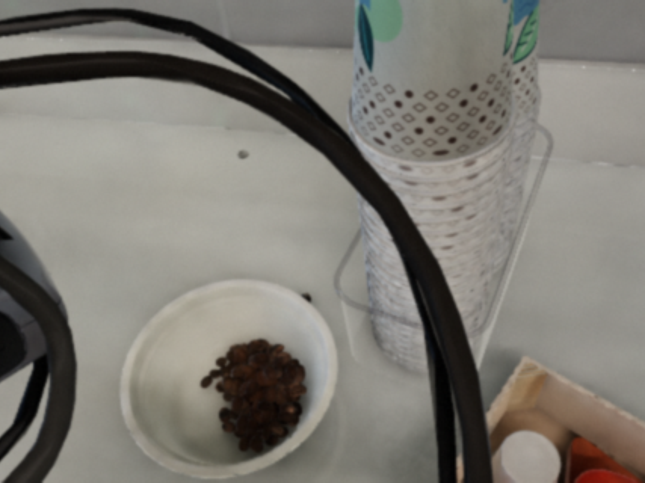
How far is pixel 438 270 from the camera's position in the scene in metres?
0.112

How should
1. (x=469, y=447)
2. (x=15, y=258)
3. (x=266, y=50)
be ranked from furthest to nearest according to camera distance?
(x=266, y=50), (x=15, y=258), (x=469, y=447)

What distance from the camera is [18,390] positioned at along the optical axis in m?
0.507

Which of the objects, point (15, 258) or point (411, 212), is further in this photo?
point (411, 212)

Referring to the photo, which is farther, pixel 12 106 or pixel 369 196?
pixel 12 106

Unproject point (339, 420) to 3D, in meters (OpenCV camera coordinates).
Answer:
(0.012, 0.134, 0.465)

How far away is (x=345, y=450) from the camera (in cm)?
45.1

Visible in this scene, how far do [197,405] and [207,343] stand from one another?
50 mm

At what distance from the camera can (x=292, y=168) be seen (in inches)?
25.28

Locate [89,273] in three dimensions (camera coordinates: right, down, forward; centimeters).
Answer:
(-21.5, 3.0, 57.8)

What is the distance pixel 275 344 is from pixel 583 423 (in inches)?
9.12

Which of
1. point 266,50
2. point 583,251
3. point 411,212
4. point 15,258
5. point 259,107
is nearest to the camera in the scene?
point 259,107

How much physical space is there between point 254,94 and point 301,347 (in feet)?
1.240

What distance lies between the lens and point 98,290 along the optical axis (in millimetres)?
564

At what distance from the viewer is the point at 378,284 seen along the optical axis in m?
0.415

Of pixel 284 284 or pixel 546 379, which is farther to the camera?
pixel 284 284

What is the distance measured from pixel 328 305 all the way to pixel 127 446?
0.626 ft

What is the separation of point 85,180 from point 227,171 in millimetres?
152

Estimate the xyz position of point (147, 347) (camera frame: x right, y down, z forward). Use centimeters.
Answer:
(-13.0, 7.9, 46.6)

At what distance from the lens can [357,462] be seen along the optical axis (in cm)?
44.4

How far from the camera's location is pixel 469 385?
105mm

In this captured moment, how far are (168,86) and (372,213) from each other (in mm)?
388

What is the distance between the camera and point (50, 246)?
23.76 inches
